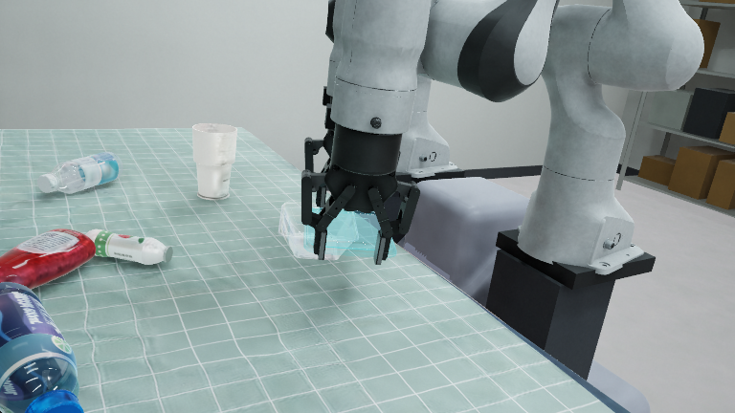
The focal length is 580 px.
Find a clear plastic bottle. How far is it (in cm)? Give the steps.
Location: (76, 176)
Opposite edges: (83, 157), (92, 186)
Size in the image = sqrt((92 - 83)**2 + (186 - 157)**2) = 30 px
Actual size ~ 5.3 cm
Distance from the camera = focal length * actual size / size in the image = 580 * 5.3 / 30 = 102.5 cm
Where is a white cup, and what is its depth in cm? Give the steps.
Location: (214, 163)
Opposite edges: (214, 123), (214, 199)
Size in the image = 199 - 123 = 76 px
Actual size ~ 14.4 cm
Distance from the camera = focal length * actual size / size in the image = 580 * 14.4 / 76 = 109.9 cm
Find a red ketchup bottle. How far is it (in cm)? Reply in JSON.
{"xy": [52, 250], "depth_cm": 70.6}
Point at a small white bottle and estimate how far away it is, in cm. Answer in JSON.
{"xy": [119, 249], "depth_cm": 77.6}
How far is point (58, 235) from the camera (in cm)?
74.0
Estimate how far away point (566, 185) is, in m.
0.88
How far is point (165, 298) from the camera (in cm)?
71.2
